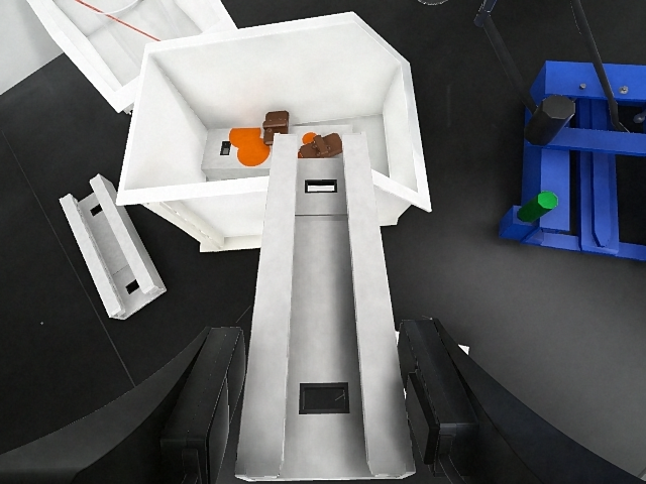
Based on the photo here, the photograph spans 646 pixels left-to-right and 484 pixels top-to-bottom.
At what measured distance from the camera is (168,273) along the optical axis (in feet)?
1.118

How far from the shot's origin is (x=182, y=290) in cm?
33.3

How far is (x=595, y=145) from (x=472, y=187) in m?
0.094

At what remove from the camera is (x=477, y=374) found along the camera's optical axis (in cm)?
9.1

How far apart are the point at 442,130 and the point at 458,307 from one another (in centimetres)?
17.7

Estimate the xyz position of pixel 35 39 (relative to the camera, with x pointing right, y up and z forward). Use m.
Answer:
(-0.366, 0.258, 0.444)

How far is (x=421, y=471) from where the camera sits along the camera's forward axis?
259 mm

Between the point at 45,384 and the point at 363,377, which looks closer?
the point at 363,377

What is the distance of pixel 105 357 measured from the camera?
0.321 metres

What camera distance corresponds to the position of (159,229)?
0.359 m

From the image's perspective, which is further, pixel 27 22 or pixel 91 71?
pixel 27 22

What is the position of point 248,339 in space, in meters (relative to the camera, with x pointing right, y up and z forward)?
(-0.066, -0.086, 0.309)

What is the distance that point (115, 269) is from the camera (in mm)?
346

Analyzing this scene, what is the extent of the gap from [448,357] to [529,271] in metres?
0.239

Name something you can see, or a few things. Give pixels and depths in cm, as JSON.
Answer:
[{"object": "white channel", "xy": [314, 244], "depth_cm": 15.9}, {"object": "green cylinder", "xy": [543, 206], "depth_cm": 24.4}, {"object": "brown block", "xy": [271, 123], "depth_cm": 34.0}]

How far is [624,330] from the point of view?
0.271 meters

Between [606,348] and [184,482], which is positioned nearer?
[184,482]

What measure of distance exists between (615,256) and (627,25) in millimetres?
260
